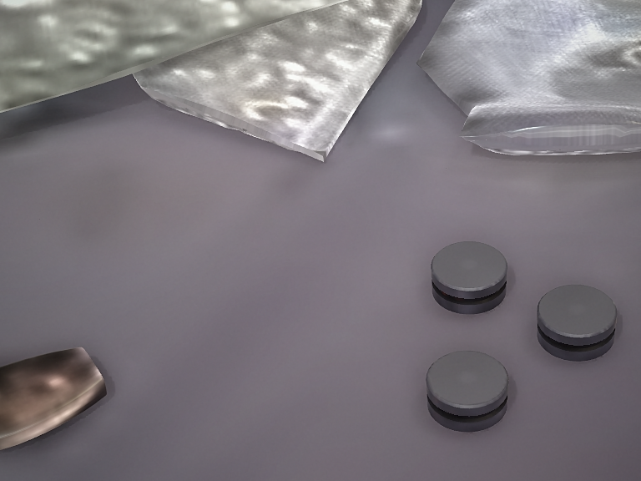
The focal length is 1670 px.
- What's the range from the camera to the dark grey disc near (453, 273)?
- 74.0 centimetres
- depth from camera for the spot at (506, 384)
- 68.4 centimetres
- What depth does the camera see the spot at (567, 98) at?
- 83.1 centimetres
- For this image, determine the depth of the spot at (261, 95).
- 86.6 centimetres
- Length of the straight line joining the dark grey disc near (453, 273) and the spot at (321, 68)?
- 18.6 centimetres
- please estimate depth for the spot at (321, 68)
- 88.2 centimetres
